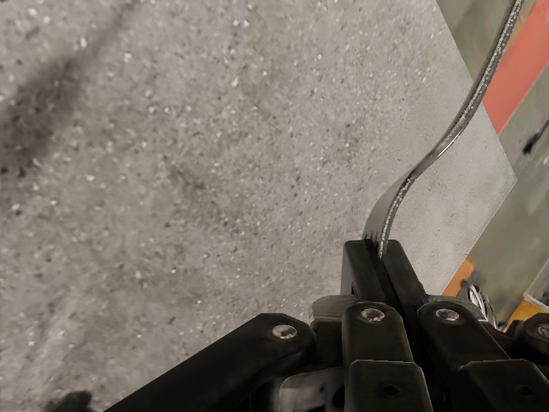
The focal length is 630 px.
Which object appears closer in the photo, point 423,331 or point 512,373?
point 512,373

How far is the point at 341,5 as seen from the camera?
0.32 metres

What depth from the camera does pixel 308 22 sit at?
0.997ft

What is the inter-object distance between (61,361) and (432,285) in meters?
0.47

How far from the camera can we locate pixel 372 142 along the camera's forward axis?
16.24 inches

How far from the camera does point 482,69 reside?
0.17 metres

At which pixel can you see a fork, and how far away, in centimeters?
(379, 213), 16.8 centimeters

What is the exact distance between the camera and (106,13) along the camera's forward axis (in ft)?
0.72

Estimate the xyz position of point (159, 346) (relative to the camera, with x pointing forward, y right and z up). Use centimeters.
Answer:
(35.0, -6.4, -7.8)

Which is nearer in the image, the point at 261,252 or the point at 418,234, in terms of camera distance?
the point at 261,252

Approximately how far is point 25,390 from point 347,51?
0.761 ft

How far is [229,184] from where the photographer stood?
0.32 meters

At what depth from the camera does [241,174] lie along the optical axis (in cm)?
32.6

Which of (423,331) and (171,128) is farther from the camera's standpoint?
(171,128)

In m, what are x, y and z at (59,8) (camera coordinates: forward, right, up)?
(0.207, -0.070, 0.065)

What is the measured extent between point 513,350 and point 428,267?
0.52 meters

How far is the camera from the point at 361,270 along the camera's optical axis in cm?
15.0
